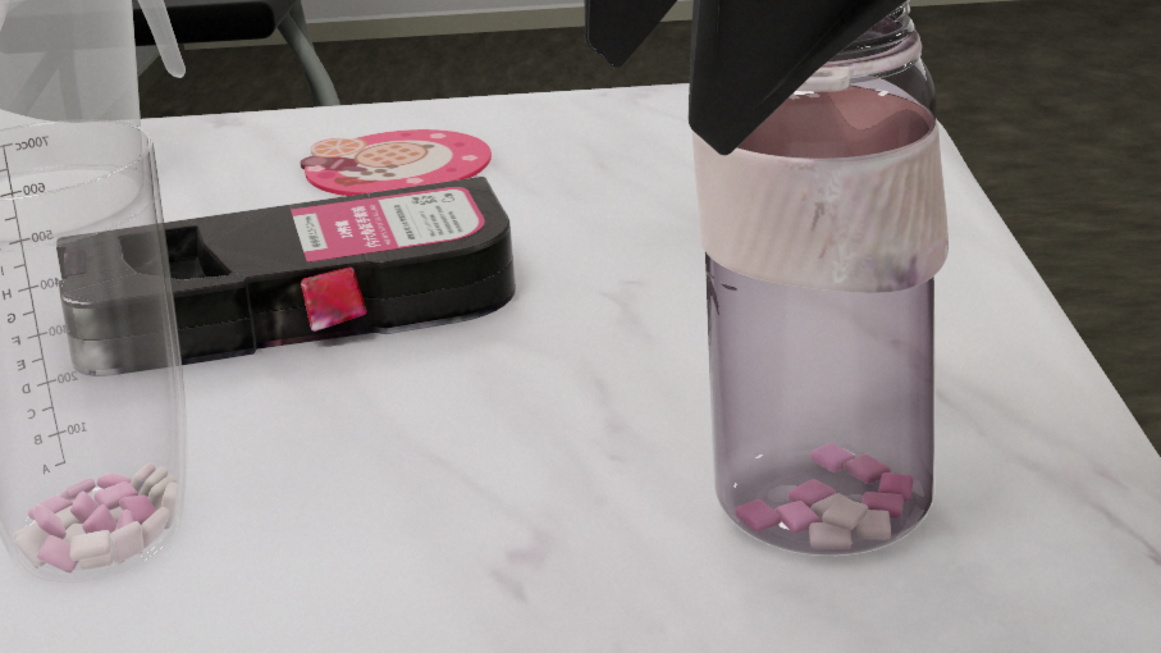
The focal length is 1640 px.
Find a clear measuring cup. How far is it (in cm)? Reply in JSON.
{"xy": [71, 300], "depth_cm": 55.5}
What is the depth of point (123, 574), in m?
0.60
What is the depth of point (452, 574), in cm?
58.3
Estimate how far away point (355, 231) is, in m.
0.81
